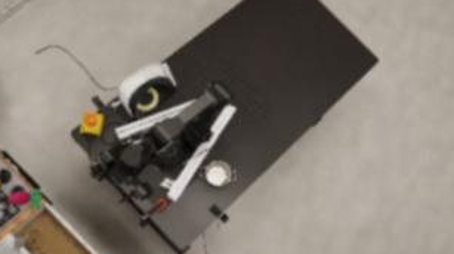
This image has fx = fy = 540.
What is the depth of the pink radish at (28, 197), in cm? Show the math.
Actual size ≈ 9.5 cm
Opposite edges: (12, 194), (39, 200)
Apparent size = √((39 - 12)² + (200 - 194)²) = 28 px
Distance from the camera = focal length × actual size / apparent size = 540 × 9.5 / 28 = 183.2 cm
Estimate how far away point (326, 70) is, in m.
2.33
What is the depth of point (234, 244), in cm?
270.3
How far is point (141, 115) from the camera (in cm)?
205.6
